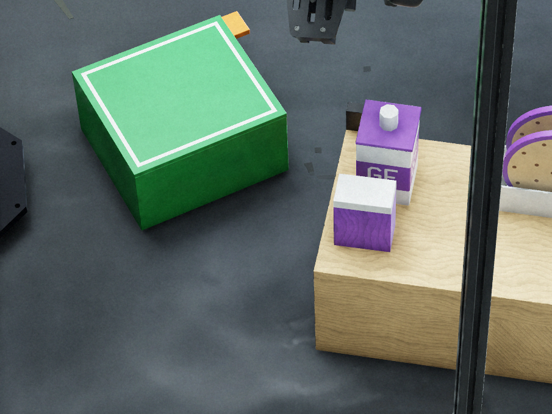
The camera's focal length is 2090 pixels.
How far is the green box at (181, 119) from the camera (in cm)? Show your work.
True size: about 19.0 cm
Opposite edges: (96, 155), (267, 84)
Apparent size = sqrt((267 - 96)^2 + (155 - 84)^2) = 185 px
Depth = focal length * true size / apparent size = 2090 * 19.0 / 185 = 214.6 cm
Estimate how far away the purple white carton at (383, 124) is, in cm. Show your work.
True size: about 5.2 cm
Opposite edges: (360, 121), (417, 129)
Apparent size = sqrt((417 - 360)^2 + (129 - 121)^2) = 58 px
Depth = focal length * true size / apparent size = 2090 * 5.2 / 58 = 187.4 cm
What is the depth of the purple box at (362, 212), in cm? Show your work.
True size: about 5.9 cm
Opposite edges: (333, 209), (395, 216)
Apparent size = sqrt((395 - 333)^2 + (216 - 209)^2) = 62 px
Depth = focal length * true size / apparent size = 2090 * 5.9 / 62 = 198.9 cm
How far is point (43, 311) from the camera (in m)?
2.005
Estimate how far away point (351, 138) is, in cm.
197.8
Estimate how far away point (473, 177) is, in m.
1.490
